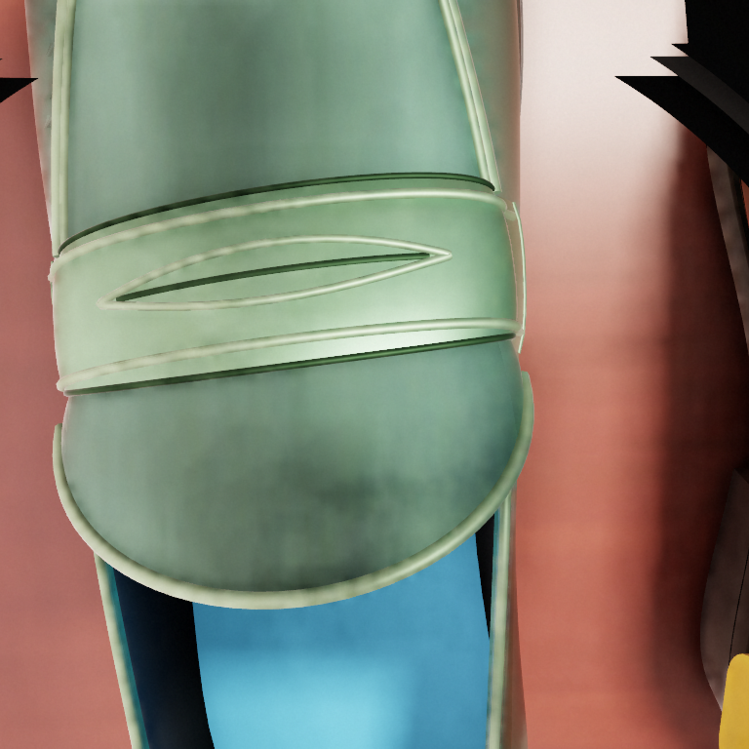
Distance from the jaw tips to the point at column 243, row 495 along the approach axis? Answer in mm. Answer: Approx. 36 millimeters.
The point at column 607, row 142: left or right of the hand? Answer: Hmm, right.
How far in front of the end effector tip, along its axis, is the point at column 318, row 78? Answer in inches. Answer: Something like 2.5 inches.
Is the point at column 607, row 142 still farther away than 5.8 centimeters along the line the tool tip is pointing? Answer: yes
